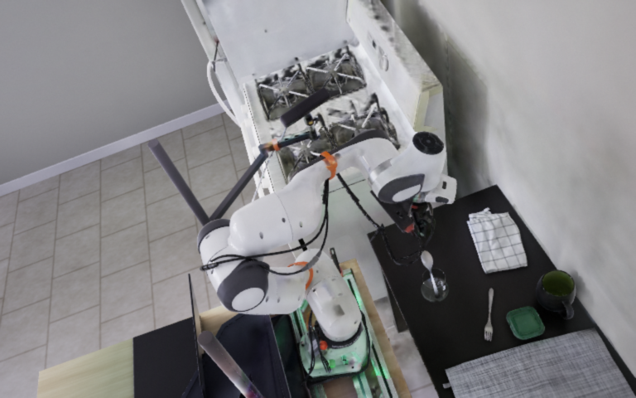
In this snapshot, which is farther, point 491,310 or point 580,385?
point 491,310

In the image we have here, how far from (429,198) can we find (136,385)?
1162 millimetres

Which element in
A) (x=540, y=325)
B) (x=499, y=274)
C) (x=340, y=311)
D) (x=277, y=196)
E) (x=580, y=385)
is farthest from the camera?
(x=499, y=274)

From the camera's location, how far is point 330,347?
1476mm

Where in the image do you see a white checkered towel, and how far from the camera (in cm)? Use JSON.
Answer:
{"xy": [494, 243], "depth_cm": 171.9}

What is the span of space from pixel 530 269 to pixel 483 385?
411 millimetres

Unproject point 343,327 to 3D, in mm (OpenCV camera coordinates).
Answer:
(60, 306, 1236)

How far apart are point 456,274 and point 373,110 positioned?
69.2cm

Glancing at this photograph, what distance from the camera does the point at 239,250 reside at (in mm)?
1036

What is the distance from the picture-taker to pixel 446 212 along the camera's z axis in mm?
1844

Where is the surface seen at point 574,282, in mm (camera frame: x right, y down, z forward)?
(729, 237, 1471)

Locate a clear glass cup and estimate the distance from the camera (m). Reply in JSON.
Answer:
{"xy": [433, 295], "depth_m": 1.584}

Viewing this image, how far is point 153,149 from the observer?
4.054ft

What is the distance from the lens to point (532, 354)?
57.84 inches

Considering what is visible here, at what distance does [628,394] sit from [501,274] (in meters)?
0.460

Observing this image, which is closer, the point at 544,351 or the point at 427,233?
the point at 427,233

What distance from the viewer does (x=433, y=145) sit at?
109.7cm

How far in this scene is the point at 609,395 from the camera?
137.1 cm

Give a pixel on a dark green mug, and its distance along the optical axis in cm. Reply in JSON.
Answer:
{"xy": [552, 288], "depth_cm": 157.6}

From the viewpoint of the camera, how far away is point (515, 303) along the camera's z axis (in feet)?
5.195
